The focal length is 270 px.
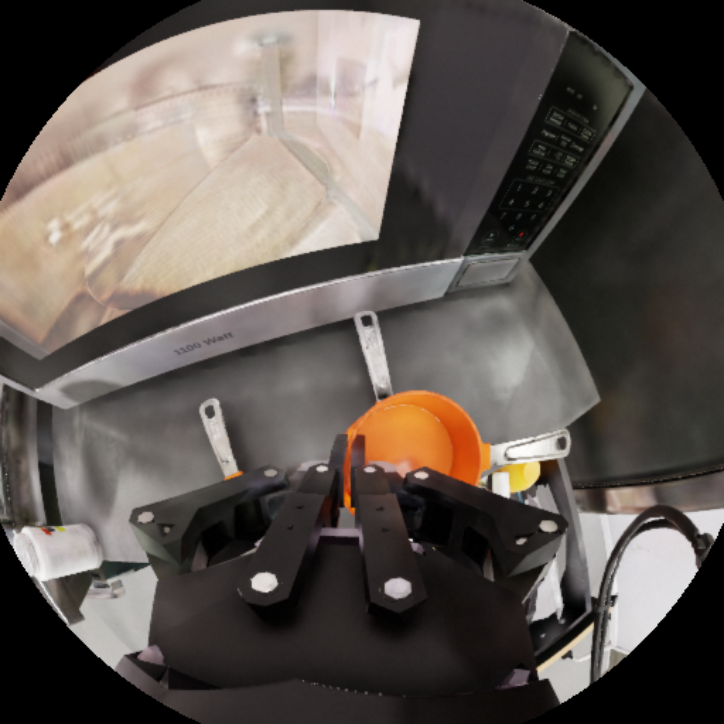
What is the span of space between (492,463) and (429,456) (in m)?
0.042

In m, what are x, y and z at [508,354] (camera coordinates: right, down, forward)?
(0.157, -0.008, 0.264)

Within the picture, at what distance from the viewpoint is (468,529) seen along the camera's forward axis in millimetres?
72

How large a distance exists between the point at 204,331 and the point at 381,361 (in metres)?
0.135

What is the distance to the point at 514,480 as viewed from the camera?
0.994 ft

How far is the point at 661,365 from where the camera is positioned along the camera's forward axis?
160mm

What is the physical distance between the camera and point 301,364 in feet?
0.796

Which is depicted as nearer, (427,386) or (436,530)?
(436,530)

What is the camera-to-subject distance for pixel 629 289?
7.20 inches

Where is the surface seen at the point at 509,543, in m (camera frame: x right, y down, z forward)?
(0.036, 0.044, 0.049)

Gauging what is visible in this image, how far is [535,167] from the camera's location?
12.5 cm

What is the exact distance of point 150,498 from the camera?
181 millimetres

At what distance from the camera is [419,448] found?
16.0 centimetres

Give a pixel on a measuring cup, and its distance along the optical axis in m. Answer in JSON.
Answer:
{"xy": [375, 369], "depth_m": 0.199}

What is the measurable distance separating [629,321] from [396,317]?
0.269 meters

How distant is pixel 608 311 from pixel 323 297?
31.4cm

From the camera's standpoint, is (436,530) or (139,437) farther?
(139,437)

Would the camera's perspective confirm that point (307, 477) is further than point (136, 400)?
No
